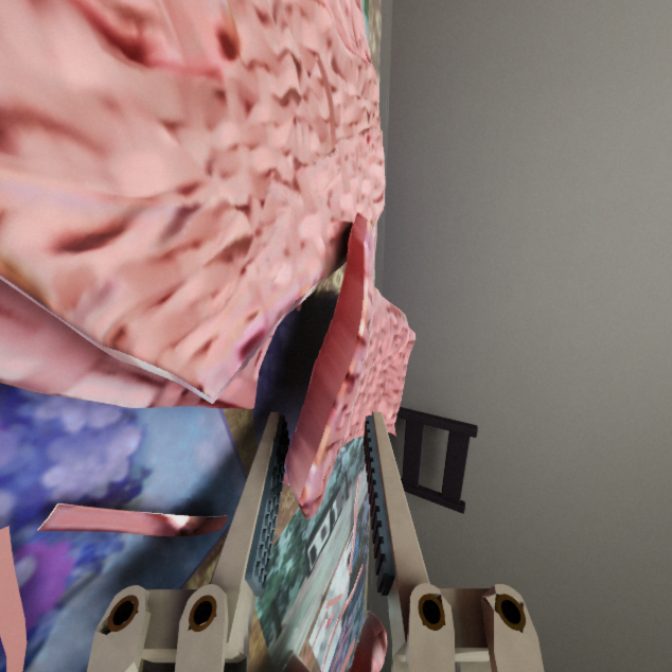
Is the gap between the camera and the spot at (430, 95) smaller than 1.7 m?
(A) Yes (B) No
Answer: (A)
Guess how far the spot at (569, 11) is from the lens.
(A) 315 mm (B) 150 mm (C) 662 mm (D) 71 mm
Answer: (C)
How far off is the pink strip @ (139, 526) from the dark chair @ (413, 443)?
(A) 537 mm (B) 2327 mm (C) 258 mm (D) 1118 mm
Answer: (D)
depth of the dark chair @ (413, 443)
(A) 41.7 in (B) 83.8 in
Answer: (A)
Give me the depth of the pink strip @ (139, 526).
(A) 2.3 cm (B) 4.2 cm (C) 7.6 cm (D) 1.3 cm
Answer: (C)
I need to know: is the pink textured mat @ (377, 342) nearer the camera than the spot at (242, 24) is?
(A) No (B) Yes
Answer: (A)
